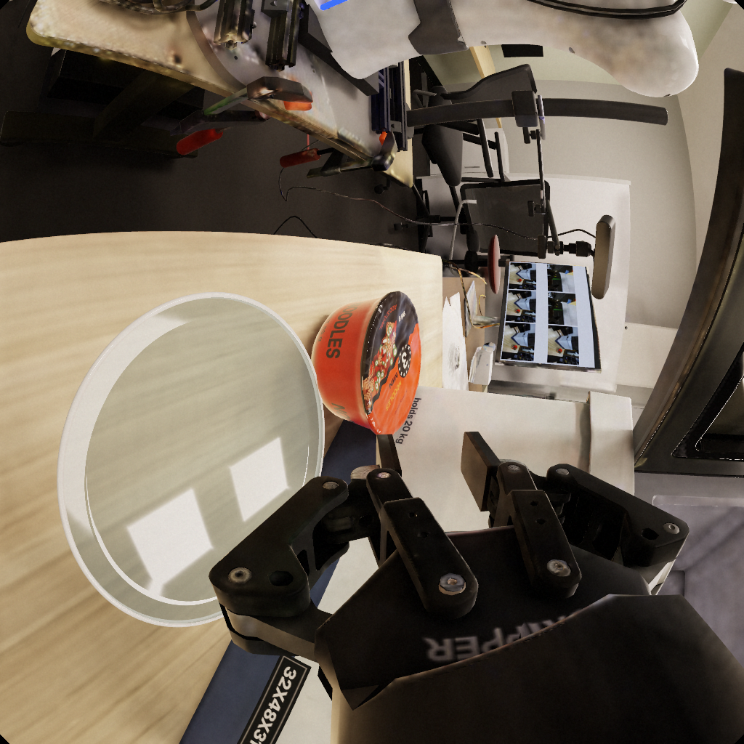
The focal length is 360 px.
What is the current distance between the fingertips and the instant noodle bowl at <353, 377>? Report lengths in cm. The instant noodle bowl is 13.7 cm away.
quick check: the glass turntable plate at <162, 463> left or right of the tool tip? Hmm, left.
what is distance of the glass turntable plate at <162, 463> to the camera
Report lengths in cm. Close to 18.5 cm.
